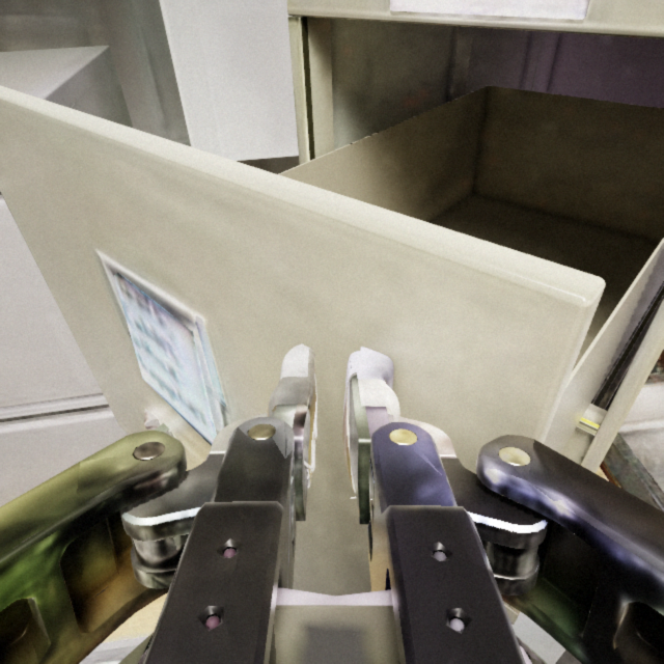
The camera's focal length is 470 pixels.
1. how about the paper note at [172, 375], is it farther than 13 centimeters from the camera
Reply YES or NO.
YES.
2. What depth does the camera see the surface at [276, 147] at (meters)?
0.955 meters.
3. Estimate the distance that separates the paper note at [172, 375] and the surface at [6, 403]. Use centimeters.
50.0 centimeters.
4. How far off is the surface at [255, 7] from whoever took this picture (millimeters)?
804 millimeters.
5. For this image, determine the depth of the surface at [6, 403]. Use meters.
0.602 meters.
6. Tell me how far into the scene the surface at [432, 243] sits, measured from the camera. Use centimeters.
9.7 centimeters.
